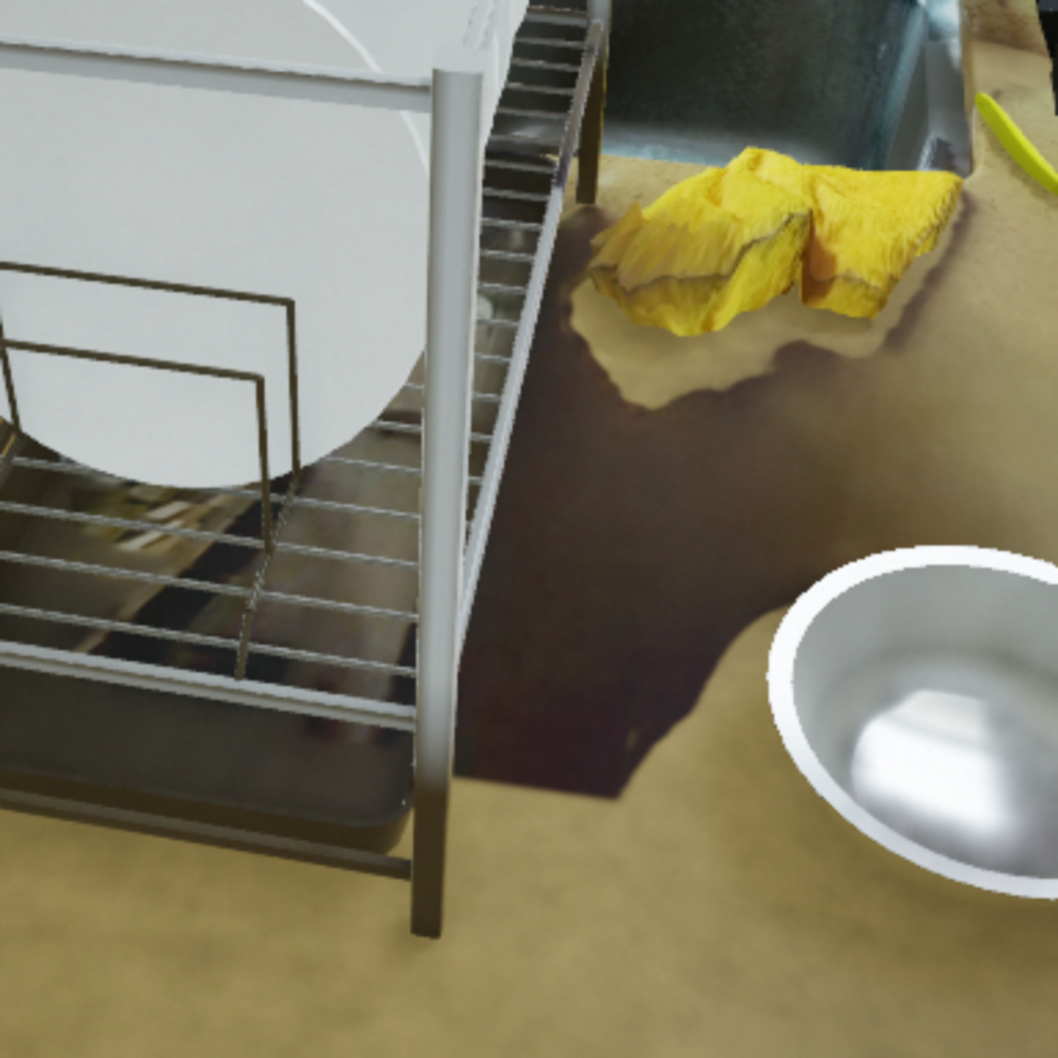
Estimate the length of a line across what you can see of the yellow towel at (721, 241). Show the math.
Actual span ≈ 20.5 cm
Edges: (592, 254), (947, 221)
Span in pixels = √((947 − 592)² + (254 − 221)²) = 357 px
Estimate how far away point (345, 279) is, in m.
0.58
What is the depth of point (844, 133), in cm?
136.1
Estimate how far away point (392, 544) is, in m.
0.78
